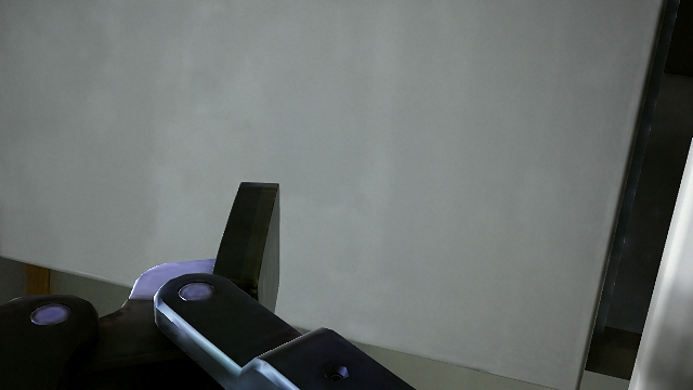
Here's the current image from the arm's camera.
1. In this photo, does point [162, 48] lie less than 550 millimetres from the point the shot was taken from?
yes
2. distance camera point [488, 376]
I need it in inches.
About 47.7 inches.
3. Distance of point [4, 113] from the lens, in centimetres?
34.7 centimetres.
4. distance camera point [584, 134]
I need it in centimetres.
It's 27.5 centimetres away.
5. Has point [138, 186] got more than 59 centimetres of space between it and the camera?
no
